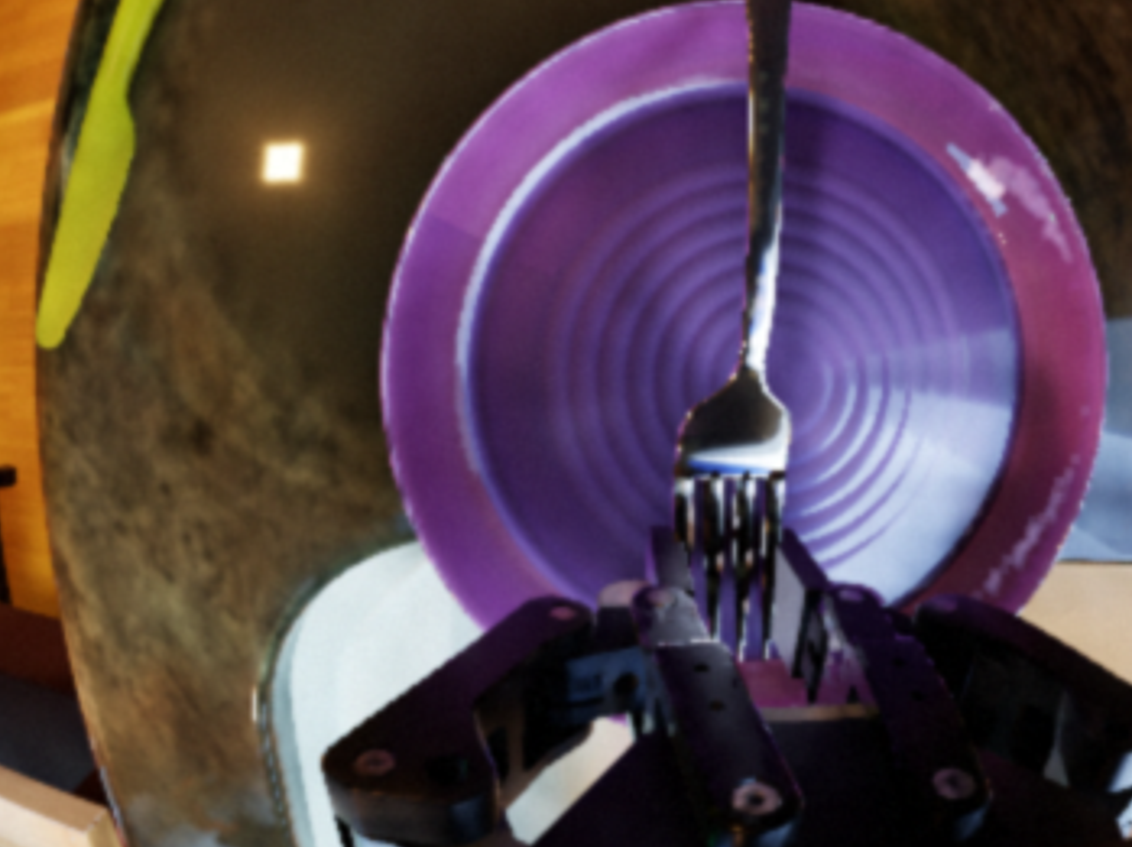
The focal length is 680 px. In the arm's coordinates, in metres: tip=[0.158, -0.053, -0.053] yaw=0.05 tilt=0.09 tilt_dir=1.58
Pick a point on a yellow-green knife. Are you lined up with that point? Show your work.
Yellow-green knife: at (66, 270)
Where the gripper would land: (713, 558)
Offset right in the image ≈ -0.192 m
Offset up in the image ≈ 0.081 m
Image right, in the arm's axes = (cos(yaw), sin(yaw)) = (cos(0.05), sin(0.05)) = (0.999, 0.050)
Image up, in the arm's axes = (-sin(yaw), cos(yaw)) = (-0.050, 0.999)
Move = offset right × image right + offset up × image up = -0.192 × (0.999, 0.050) + 0.081 × (-0.050, 0.999) = (-0.196, 0.071) m
New position = tip + move = (0.158, -0.053) + (-0.196, 0.071) = (-0.038, 0.018) m
Length of the move = √((-0.196)² + 0.071²) = 0.208 m
Lined up (within 0.02 m)? 0.208 ≥ 0.02, so no
